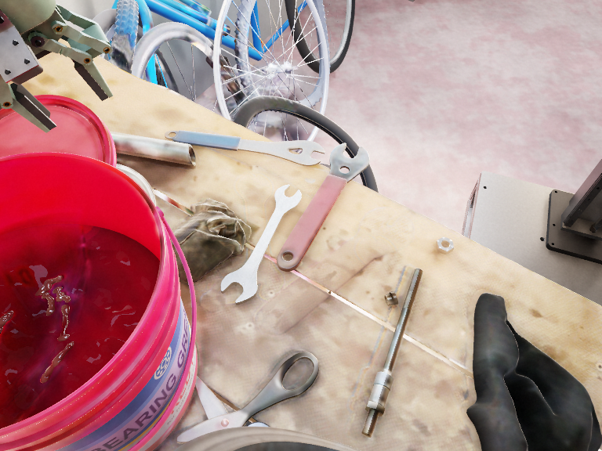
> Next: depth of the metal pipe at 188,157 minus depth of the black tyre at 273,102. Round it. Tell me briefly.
Something like -99 cm.
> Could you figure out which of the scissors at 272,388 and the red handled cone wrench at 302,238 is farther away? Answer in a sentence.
The red handled cone wrench is further.
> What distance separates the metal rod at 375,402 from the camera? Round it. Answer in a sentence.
The metal rod at 375,402 sits about 43 cm away.
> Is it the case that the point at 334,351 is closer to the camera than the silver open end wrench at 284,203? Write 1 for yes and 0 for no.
1
